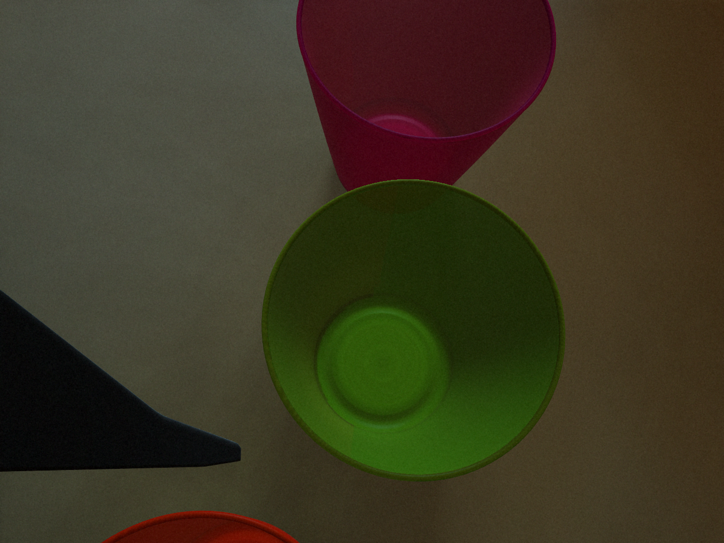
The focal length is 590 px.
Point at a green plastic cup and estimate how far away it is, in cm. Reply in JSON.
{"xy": [449, 371], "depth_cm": 22.9}
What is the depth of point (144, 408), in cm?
8.6
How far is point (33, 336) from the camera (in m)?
0.065
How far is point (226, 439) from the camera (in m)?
0.115
